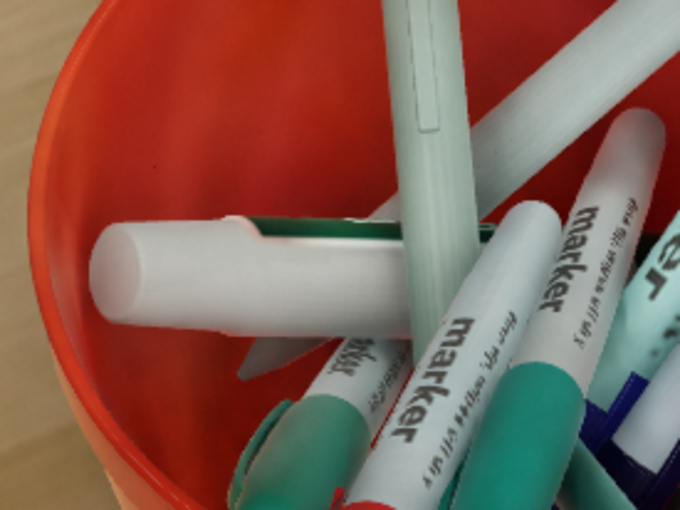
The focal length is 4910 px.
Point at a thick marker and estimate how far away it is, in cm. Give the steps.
Location: (265, 256)
Opposite edges: (250, 336), (252, 215)
Size in pixels = √((252 − 250)² + (336 − 215)²) = 121 px
Real size ≈ 1.6 cm
Depth = focal length × real size / size in pixels = 4910 × 1.6 / 121 = 64.9 cm
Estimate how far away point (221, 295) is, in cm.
63.2
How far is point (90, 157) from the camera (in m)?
0.640
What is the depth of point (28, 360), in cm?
71.0
